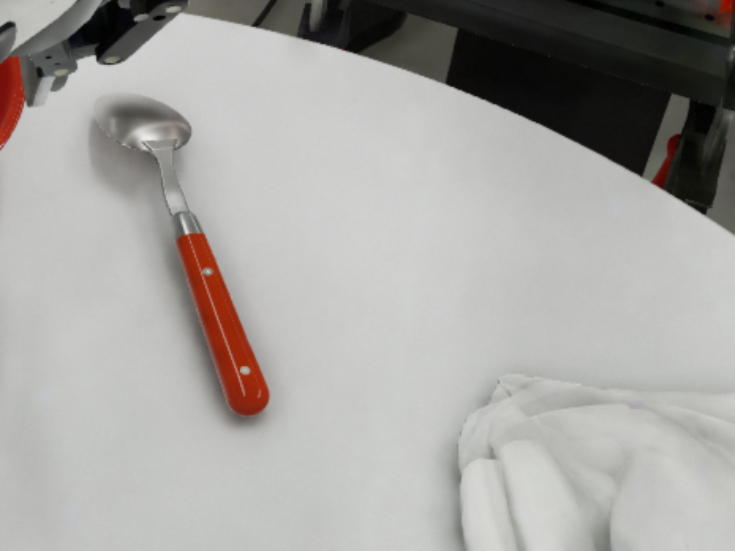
Could you estimate how far the spoon @ (163,128) is from the camera in mm? Tell me briefly.

From where the picture was taken, the spoon @ (163,128) is about 715 mm away.

Could you estimate how far pixel (8,116) is from the camera in mm? Tell me briefly.

From where the picture was taken, pixel (8,116) is about 657 mm away.

Could you estimate how far pixel (438,84) is from the camera in mm? Tell me briefly.

From where the picture was taken, pixel (438,84) is about 796 mm away.

